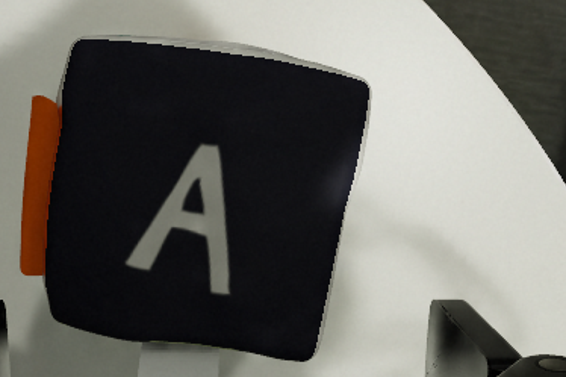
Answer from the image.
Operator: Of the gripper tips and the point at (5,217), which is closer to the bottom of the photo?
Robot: The gripper tips are nearer the bottom of the photo than the point at (5,217).
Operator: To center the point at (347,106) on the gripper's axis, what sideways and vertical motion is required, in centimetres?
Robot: Move 3 centimetres right and 5 centimetres up.
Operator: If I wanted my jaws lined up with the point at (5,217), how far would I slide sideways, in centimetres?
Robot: Approximately 10 centimetres left.
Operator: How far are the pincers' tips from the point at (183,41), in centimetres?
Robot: 7 centimetres in a straight line.
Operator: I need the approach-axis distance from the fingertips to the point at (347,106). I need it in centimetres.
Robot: Still 3 centimetres.
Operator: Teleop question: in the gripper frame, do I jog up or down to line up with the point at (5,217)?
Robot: It's down in the gripper's frame.
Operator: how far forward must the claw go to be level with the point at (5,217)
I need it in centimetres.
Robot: 19 centimetres ahead.
